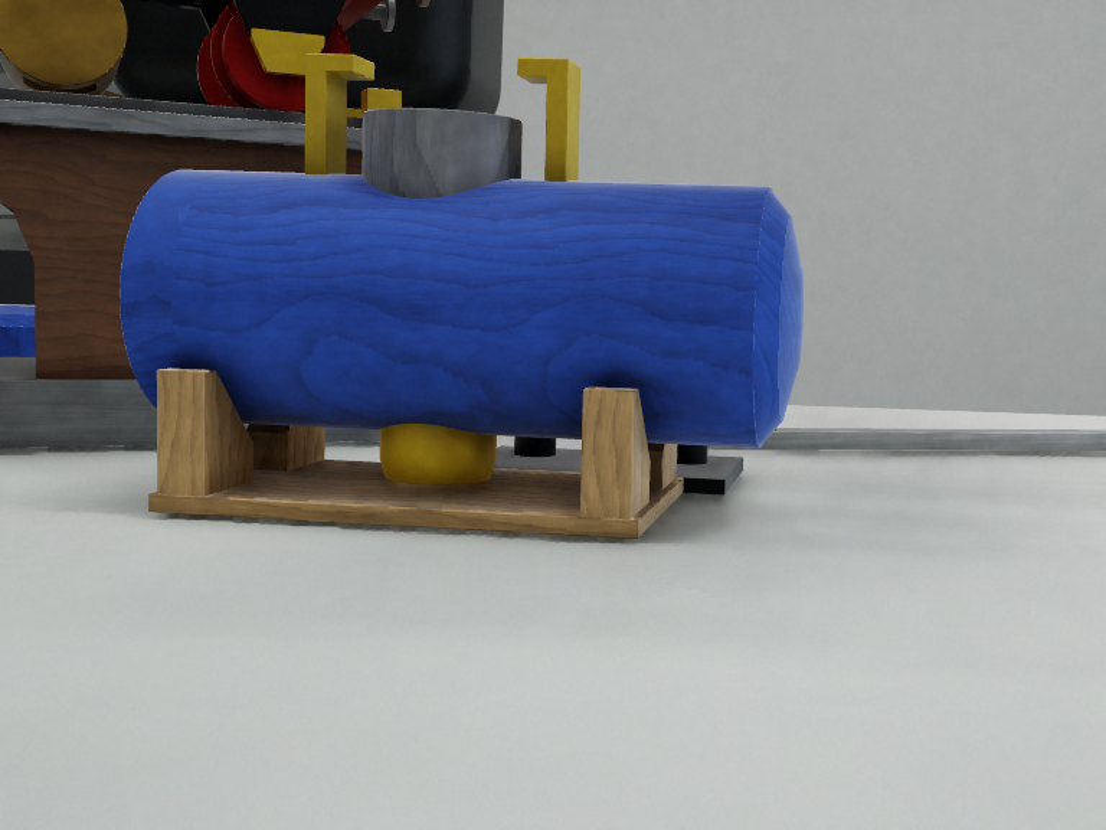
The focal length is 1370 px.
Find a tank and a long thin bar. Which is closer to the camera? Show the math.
Tank: at (294, 316), depth ≈ 32.6 cm
Long thin bar: at (1001, 440), depth ≈ 52.0 cm
Compare the depths: 32.6 < 52.0
Closer: tank
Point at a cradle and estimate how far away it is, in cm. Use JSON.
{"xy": [546, 476], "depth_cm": 38.2}
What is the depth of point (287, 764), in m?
0.17
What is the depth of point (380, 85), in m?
0.80
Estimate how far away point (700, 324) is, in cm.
31.5
